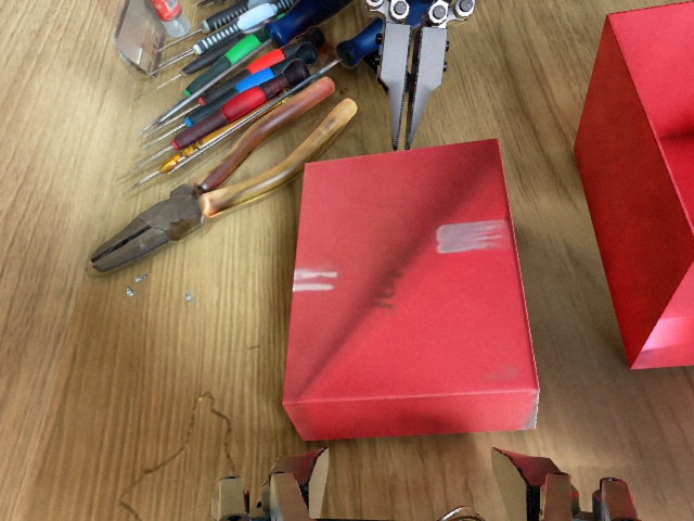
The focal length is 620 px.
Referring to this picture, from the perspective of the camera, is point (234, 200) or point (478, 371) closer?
point (478, 371)

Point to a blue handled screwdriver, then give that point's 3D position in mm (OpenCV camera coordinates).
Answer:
(305,15), at (-29, -168, 428)

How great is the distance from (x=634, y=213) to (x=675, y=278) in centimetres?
4.1

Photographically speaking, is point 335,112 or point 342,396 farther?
point 335,112

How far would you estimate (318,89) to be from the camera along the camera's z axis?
0.387m

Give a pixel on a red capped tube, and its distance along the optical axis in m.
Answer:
(180, 21), 0.474 m

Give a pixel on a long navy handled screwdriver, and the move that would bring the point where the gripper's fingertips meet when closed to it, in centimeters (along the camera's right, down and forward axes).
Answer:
(360,45), offset (-1.5, -21.1, 15.8)

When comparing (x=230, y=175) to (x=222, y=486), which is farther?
(x=230, y=175)

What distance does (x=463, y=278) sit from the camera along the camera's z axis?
252 millimetres

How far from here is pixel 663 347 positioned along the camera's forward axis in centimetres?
23.6

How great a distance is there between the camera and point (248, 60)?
16.77 inches

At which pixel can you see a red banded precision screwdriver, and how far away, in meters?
[267,61], 0.415 meters

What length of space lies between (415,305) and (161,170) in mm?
209

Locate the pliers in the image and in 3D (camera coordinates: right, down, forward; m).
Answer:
[114,252], at (-0.129, -0.005, 0.346)

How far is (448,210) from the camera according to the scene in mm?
275

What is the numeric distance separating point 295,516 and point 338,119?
270 mm

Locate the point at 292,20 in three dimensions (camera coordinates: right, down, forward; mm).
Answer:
(-38, -164, 427)

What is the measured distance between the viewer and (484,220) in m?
0.267

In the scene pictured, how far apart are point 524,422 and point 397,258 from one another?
8.3 centimetres

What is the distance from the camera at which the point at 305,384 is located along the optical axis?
0.240 metres

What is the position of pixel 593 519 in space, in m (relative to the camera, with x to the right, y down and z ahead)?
(0.065, 0.068, 0.163)

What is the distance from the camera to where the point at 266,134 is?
0.380 m
